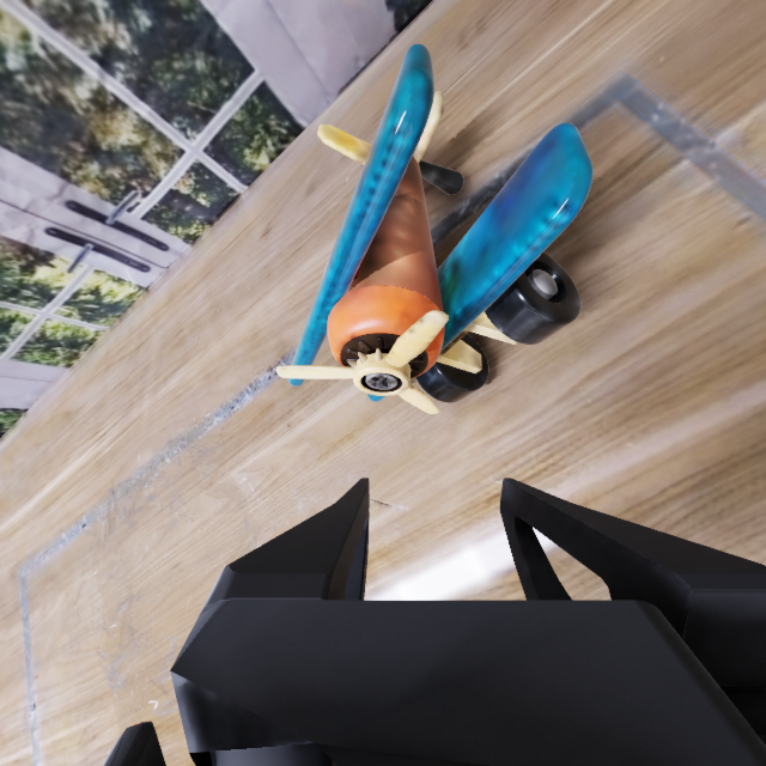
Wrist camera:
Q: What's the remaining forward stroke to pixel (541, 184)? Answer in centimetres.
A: 7.7 cm
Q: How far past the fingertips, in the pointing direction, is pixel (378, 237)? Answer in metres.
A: 0.136 m
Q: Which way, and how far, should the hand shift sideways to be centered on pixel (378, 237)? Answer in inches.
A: 0.9 in left
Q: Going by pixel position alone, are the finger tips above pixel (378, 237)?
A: No
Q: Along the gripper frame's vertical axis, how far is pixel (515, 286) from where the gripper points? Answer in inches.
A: 2.6 in up
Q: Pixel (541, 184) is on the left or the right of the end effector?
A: Right
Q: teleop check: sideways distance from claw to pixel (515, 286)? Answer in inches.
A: 2.3 in right
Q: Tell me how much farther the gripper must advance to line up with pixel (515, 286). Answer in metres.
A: 0.103 m
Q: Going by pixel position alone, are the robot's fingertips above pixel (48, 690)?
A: Yes
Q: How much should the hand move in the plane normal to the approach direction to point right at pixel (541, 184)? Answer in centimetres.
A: 5.5 cm right and 11.5 cm up
